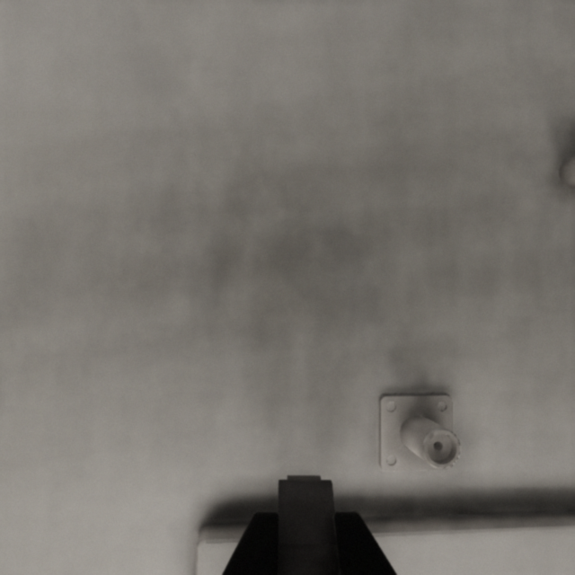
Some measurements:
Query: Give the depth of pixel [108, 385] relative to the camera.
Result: 0.121 m.
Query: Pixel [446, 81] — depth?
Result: 0.133 m.
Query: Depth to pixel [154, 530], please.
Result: 0.121 m.
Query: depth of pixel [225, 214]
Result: 0.126 m.
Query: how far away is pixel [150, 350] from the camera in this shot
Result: 0.123 m.
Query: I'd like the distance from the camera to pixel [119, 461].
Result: 0.121 m.
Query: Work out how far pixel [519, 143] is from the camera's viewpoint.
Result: 0.134 m.
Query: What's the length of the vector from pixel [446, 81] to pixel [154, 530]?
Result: 0.127 m.
